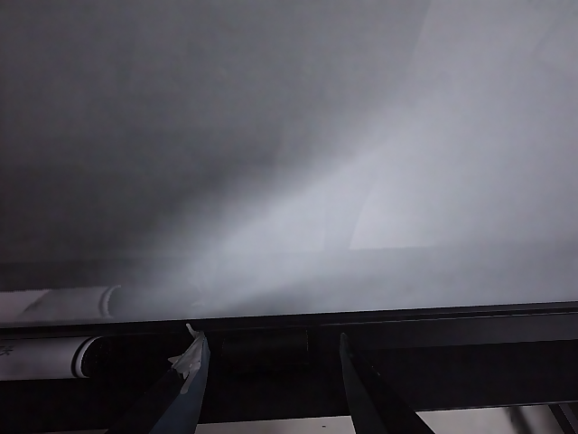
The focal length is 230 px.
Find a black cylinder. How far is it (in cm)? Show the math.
Location: (247, 349)
Opposite edges: (222, 356), (307, 347)
Size in the image = √((307 - 222)² + (356 - 347)²) = 85 px
Physical size ≈ 3.6 cm
Distance from the camera = focal length · physical size / size in the image = 230 · 3.6 / 85 = 9.7 cm
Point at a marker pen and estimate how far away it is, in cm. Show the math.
Location: (33, 359)
Opposite edges: (55, 338), (56, 378)
Size in the image = √((56 - 55)² + (378 - 338)²) = 40 px
Physical size ≈ 1.6 cm
Distance from the camera = focal length · physical size / size in the image = 230 · 1.6 / 40 = 9.2 cm
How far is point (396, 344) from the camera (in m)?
0.108
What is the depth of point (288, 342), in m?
0.096
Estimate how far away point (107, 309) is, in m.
0.086
